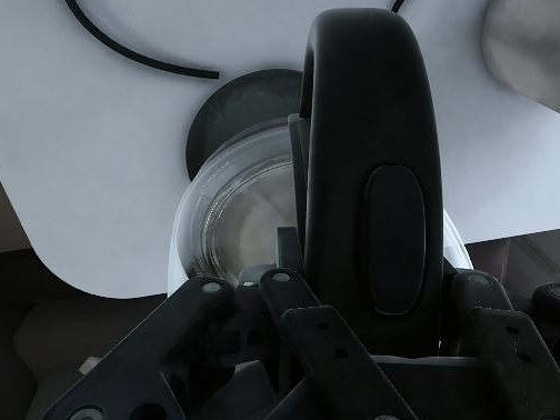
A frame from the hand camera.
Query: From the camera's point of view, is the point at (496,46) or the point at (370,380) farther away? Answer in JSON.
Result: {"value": "point at (496,46)"}
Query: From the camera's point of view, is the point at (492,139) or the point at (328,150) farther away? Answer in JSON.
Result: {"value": "point at (492,139)"}
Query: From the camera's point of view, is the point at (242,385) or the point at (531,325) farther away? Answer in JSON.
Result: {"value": "point at (242,385)"}
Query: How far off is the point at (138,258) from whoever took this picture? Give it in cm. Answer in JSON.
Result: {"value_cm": 43.1}
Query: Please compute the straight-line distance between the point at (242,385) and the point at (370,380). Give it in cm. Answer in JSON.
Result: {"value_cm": 8.1}
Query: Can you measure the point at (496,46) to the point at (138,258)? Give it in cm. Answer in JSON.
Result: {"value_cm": 34.5}
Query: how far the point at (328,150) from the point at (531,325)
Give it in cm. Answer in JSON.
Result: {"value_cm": 6.5}
